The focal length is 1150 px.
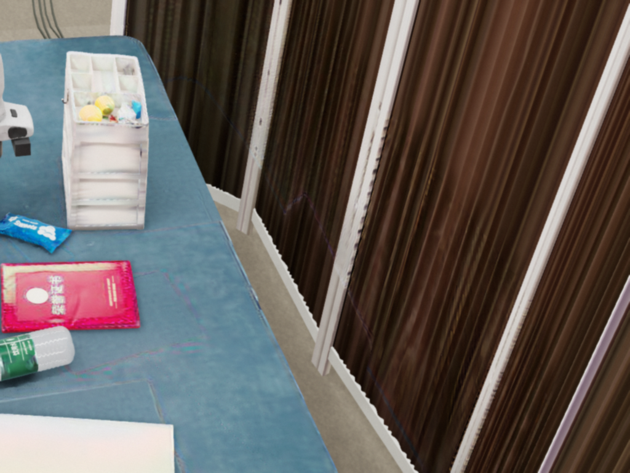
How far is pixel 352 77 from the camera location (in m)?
2.468

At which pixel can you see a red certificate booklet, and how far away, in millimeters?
(51,288), 1955 millimeters

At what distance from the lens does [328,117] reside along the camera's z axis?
2.614m

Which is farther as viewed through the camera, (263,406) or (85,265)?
(85,265)

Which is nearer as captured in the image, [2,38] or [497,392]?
[497,392]

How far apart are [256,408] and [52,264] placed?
1.501ft

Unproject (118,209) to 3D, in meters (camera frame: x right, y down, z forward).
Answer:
(-0.354, -0.049, 2.070)

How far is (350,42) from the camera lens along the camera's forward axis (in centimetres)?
246.5

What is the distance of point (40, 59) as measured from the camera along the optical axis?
246.6 centimetres

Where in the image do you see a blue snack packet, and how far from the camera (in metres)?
(19, 226), 2.044 metres

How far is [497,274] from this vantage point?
212.4 cm

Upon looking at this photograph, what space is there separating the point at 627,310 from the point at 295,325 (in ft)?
5.876

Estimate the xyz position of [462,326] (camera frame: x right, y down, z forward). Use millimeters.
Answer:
(293, 177, 2272)

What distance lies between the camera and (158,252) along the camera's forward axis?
6.803 feet

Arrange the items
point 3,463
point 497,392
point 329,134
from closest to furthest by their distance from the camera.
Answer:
point 3,463
point 497,392
point 329,134

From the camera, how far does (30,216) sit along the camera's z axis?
2.092 meters

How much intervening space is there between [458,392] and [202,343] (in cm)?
64.8

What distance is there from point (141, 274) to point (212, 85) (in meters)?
1.079

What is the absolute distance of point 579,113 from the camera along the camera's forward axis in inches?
72.21

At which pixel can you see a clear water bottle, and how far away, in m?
[20, 348], 1.774 m
